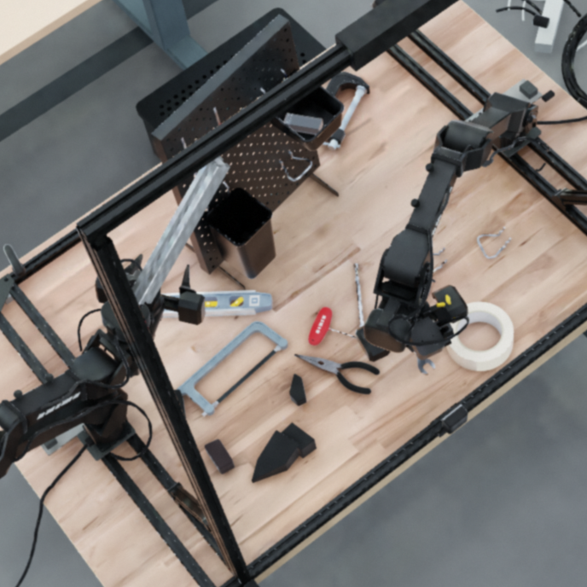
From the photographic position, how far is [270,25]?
2430 mm

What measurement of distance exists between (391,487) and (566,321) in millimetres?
838

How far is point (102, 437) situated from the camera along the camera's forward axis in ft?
8.22

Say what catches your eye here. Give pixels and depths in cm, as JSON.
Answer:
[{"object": "red handled screwdriver", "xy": [314, 337], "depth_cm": 260.2}, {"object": "blue spirit level", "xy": [257, 305], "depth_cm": 264.4}]

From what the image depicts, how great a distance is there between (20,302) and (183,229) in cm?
121.2

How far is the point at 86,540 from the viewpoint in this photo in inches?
97.49

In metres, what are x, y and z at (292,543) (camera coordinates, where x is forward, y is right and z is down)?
(2.413, -0.002, 0.410)

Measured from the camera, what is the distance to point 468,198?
8.948 ft

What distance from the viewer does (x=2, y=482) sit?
3.37 metres

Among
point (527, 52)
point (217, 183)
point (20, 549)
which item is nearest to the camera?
point (217, 183)

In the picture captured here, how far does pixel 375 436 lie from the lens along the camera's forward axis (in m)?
2.51

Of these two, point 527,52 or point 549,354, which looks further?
point 527,52

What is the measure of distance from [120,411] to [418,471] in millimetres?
1016

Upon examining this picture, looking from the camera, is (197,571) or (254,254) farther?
(254,254)

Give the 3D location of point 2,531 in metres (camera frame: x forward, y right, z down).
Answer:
(3.307, -0.655, 0.536)

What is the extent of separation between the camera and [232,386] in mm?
2578

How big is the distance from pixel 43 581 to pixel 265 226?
1141 mm

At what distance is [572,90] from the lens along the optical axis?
370.0 cm
